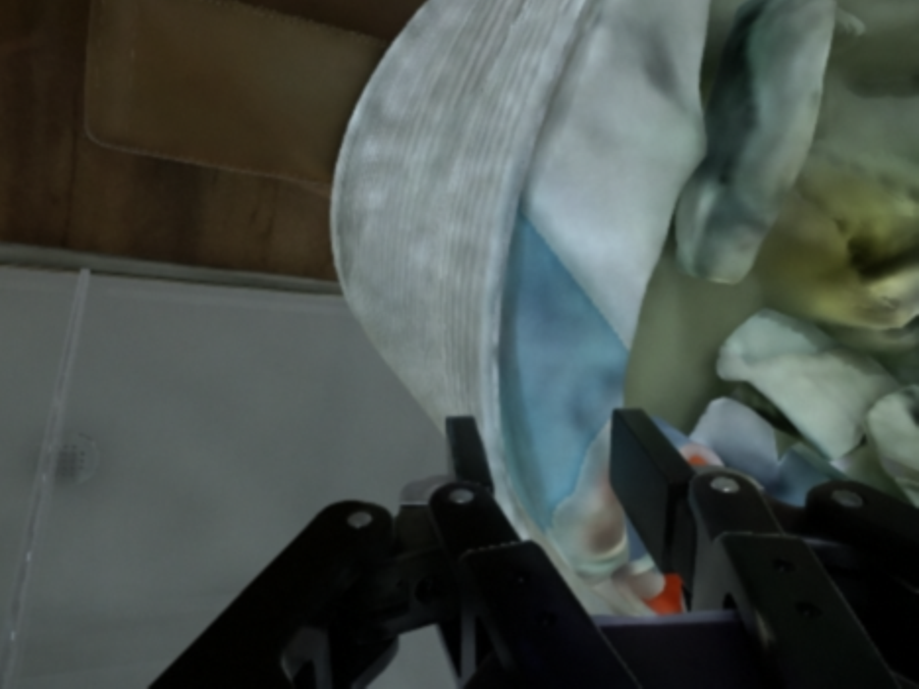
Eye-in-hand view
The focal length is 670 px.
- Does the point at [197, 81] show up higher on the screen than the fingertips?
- Yes.
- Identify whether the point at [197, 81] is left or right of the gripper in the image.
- For the point at [197, 81], it's left.
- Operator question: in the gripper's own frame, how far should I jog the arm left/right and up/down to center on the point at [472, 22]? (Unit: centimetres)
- Aligning the claw with the point at [472, 22] in gripper coordinates takes 0.1 cm to the left and 12.8 cm up.
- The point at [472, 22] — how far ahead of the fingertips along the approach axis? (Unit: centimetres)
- 18.4 cm from the fingertips.
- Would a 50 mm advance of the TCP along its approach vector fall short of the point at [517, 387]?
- No.
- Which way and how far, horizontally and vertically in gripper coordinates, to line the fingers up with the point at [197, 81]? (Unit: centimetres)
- It's 16.6 cm to the left and 11.2 cm up in the gripper's frame.
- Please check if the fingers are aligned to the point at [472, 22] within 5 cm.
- No.
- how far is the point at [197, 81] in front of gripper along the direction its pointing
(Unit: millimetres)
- About 304 mm along the axis.
